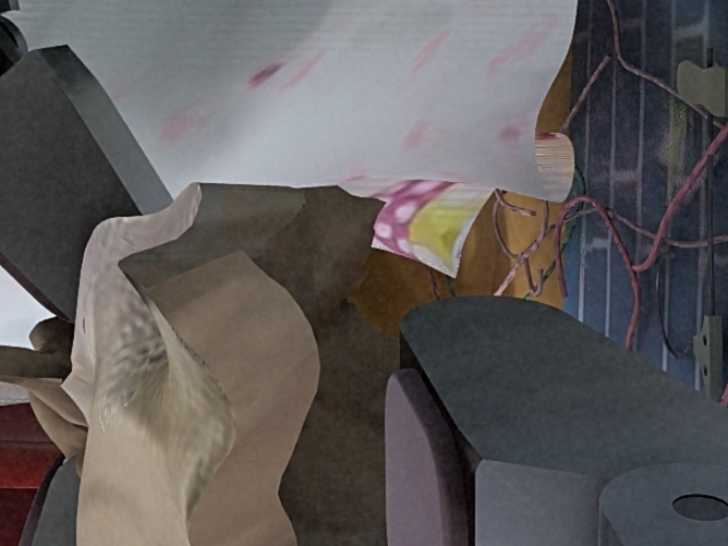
The depth of the pink wire hanger at (557, 252) is 86 cm.
Measured from the camera, the olive-green clothes hanger at (710, 350) is 69 cm away.
Between the point at (215, 437) and the point at (595, 292), the one lying at greater depth is the point at (595, 292).
